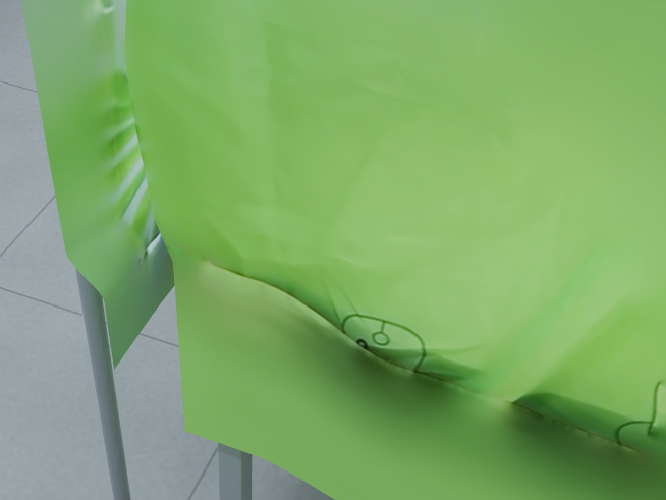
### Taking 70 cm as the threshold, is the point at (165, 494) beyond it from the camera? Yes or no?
Yes.

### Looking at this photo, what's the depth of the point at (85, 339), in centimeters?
About 186 cm.

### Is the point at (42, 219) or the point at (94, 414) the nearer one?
The point at (94, 414).

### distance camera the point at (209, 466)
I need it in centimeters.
About 167 cm.

